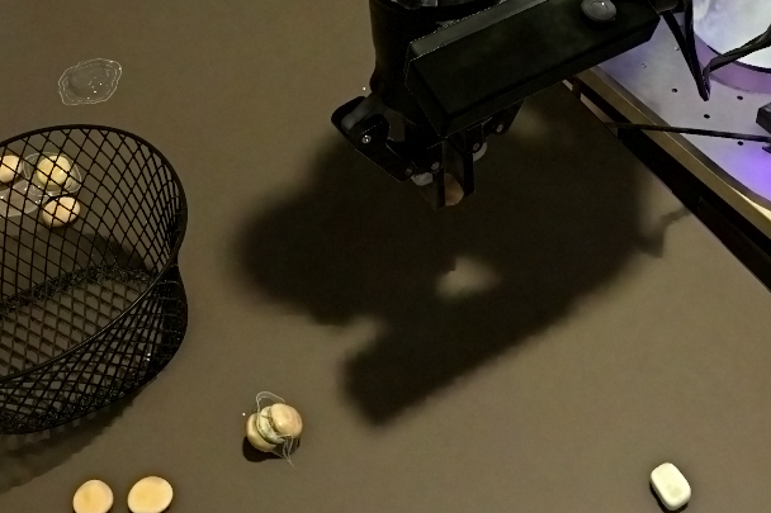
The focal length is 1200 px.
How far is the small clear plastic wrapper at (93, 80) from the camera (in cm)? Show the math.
Physical span ≈ 4.7 cm
Edges: (58, 83), (119, 79)
Span in the image = √((119 - 58)² + (83 - 79)²) = 61 px
Depth = focal length · physical span / span in the image = 1200 · 4.7 / 61 = 92.5 cm
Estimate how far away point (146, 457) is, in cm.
71.3
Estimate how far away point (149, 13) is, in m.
1.008
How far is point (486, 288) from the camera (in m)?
0.806
